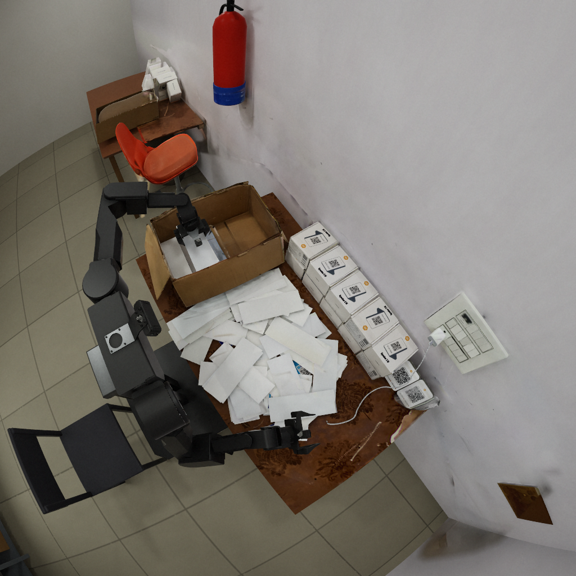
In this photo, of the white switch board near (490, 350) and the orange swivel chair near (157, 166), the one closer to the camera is the white switch board.
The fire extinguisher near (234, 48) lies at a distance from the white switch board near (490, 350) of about 1492mm.
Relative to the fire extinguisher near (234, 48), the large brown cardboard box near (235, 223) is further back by 480mm.
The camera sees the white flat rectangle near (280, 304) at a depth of 1219mm.
